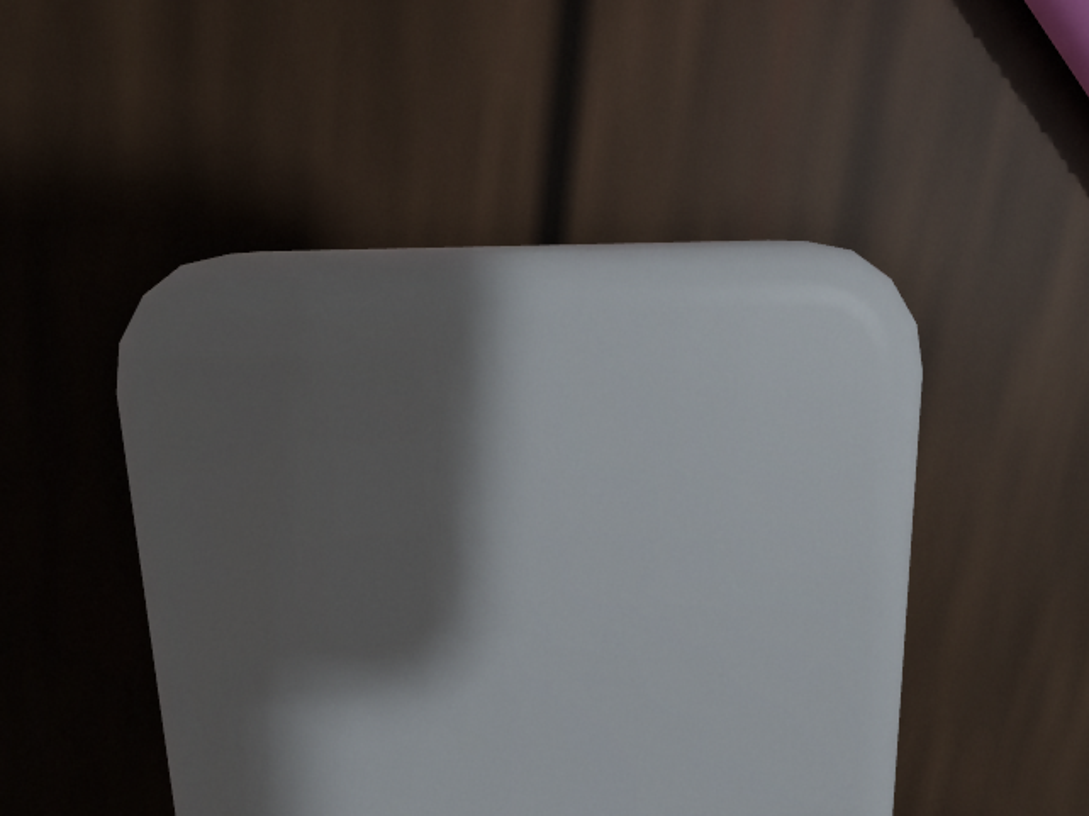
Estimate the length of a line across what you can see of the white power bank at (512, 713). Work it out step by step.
Physical size ≈ 5.7 cm
Edge pixels: (161, 713), (898, 713)
Apparent size = 898 - 161 = 737 px
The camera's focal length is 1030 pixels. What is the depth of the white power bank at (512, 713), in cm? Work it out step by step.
Depth = focal length * physical size / apparent size = 1030 * 5.7 / 737 = 8.0 cm
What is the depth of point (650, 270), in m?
0.071
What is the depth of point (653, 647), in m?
0.078
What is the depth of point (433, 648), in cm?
7.7
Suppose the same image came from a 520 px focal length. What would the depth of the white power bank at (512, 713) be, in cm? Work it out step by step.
Depth = focal length * physical size / apparent size = 520 * 5.7 / 737 = 4.0 cm
